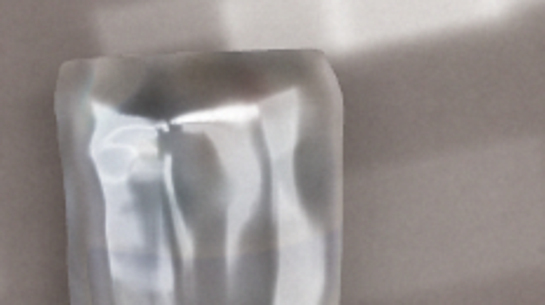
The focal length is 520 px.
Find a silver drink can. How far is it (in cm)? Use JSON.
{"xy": [207, 266], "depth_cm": 7.7}
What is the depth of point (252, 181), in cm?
7.5
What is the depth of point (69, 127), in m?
0.085
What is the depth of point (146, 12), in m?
0.122
